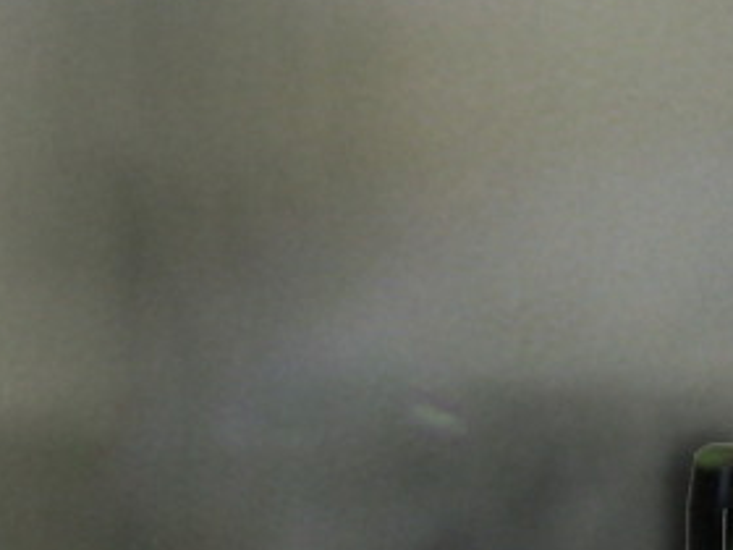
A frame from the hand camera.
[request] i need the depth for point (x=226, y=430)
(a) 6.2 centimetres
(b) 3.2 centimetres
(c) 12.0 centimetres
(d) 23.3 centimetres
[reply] c
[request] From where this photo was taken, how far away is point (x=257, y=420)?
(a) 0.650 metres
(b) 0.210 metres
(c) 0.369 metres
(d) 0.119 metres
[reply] d
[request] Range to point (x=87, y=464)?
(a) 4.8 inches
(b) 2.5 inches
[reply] a
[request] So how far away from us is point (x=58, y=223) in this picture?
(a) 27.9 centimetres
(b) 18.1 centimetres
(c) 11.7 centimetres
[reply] c
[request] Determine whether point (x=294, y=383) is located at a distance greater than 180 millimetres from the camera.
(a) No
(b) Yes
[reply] a
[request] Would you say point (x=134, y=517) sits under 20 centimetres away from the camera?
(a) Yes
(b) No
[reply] a
